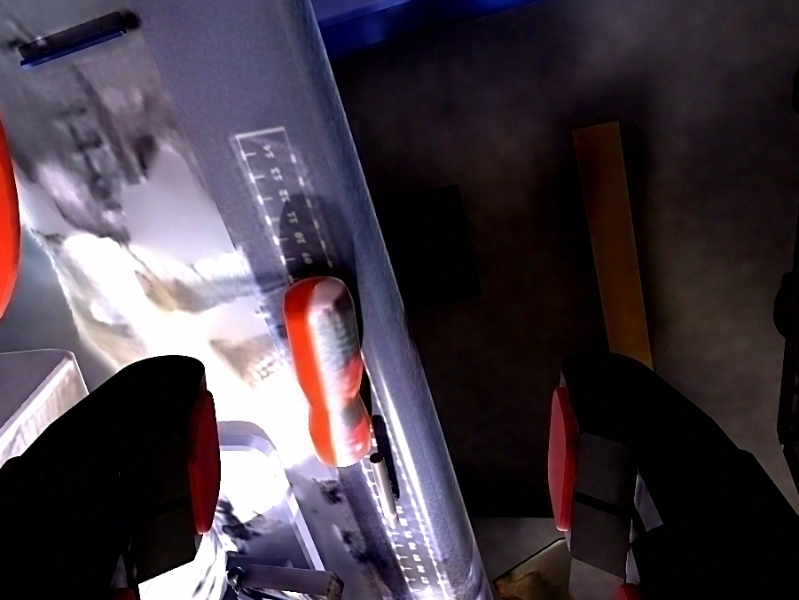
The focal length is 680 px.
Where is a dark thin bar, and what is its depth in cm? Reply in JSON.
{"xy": [99, 40], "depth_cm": 26.0}
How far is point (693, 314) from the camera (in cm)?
111.3
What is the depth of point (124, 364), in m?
0.358
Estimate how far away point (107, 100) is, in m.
0.278
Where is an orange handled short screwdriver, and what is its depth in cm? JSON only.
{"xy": [322, 375], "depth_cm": 29.0}
